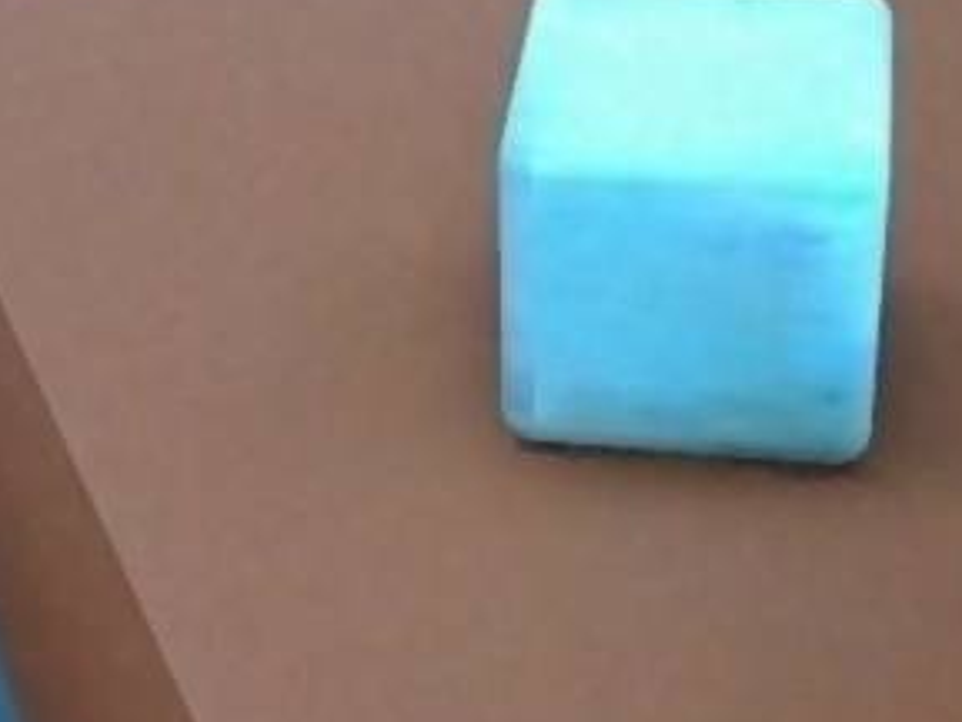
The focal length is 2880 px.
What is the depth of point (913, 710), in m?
0.177
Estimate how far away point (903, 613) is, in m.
0.184
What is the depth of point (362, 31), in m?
0.254
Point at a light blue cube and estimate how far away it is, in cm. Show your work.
Position in the image: (729, 332)
Endpoints: (501, 212), (884, 227)
Size in pixels = sqrt((884 - 501)**2 + (227 - 212)**2) = 383 px
Physical size ~ 2.5 cm
Depth = focal length * physical size / size in pixels = 2880 * 2.5 / 383 = 18.8 cm
